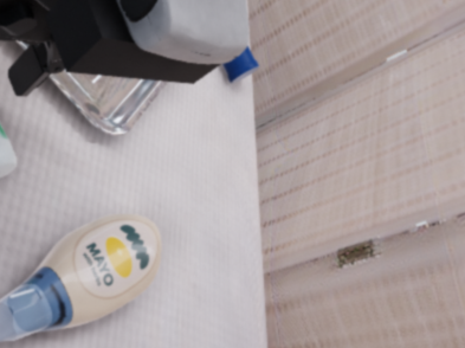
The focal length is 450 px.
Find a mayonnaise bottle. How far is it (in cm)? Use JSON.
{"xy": [69, 288], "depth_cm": 31.2}
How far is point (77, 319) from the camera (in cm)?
32.1
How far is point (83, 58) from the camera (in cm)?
18.1
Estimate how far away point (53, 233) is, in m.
0.368
